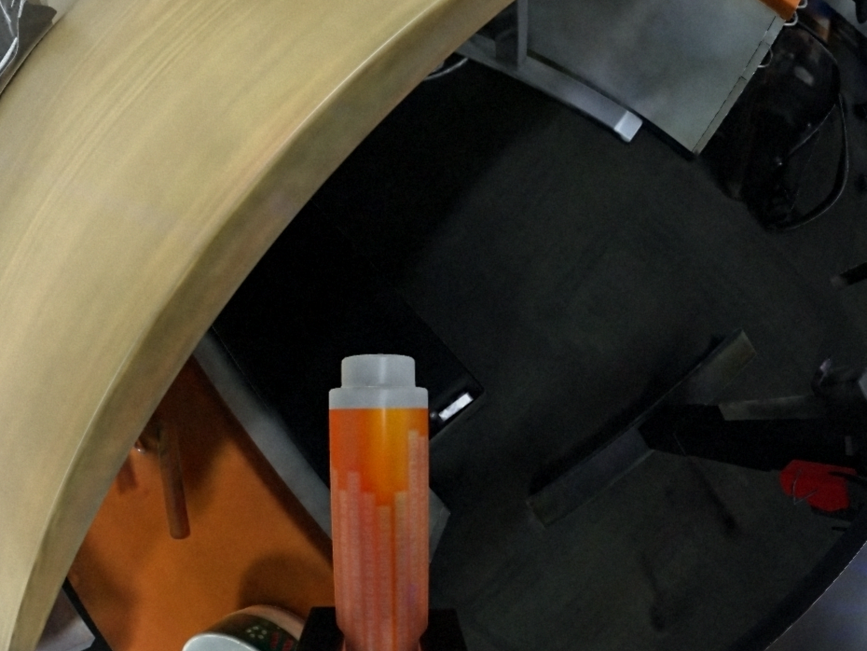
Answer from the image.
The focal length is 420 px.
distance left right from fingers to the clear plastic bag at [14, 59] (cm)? Left by 31.1 centimetres
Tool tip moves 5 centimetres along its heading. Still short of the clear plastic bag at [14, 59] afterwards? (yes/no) Yes
